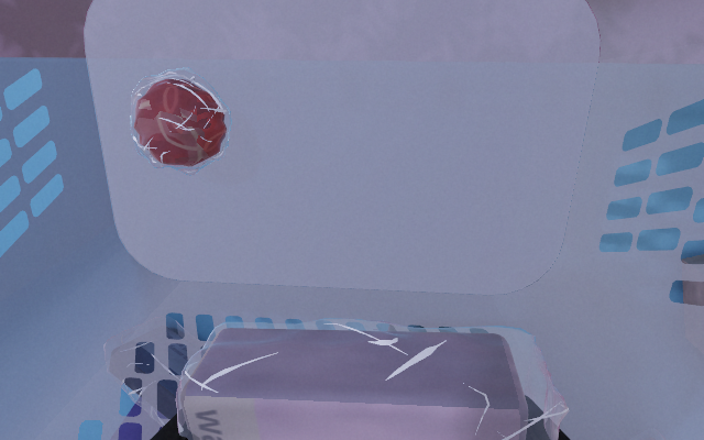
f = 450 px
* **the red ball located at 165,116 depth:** 17.4 cm.
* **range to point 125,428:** 22.5 cm.
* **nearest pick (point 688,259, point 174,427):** Point 174,427.
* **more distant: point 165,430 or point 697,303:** Point 697,303.
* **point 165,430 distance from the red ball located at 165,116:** 12.5 cm.
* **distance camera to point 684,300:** 23.0 cm.
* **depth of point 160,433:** 8.4 cm.
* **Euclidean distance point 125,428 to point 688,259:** 29.1 cm.
